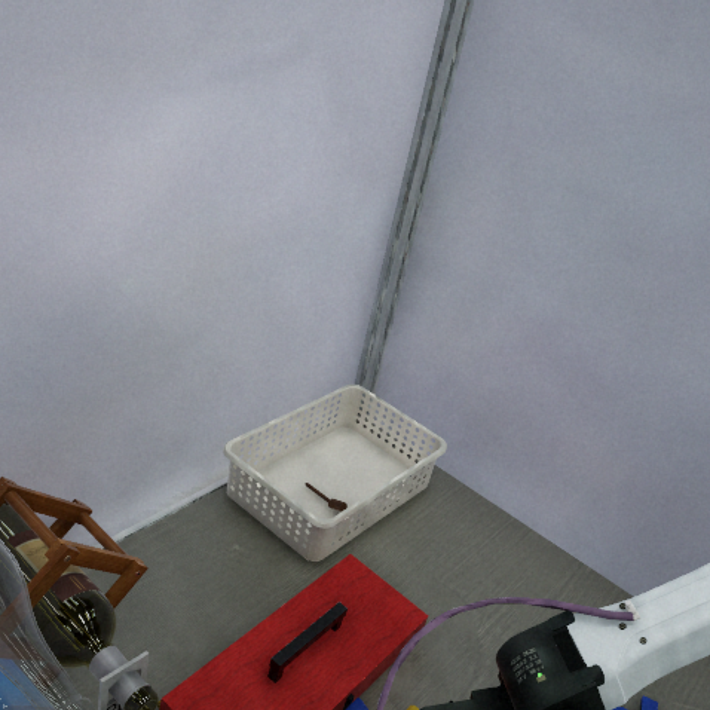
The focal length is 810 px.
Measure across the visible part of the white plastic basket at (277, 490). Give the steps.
True size ~ 21.5 cm
Edges: (295, 410), (374, 522)
Size in the image = sqrt((374 - 295)**2 + (522 - 410)**2) = 137 px
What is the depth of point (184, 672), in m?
0.924
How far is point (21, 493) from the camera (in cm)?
80.2
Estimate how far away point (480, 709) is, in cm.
65.0
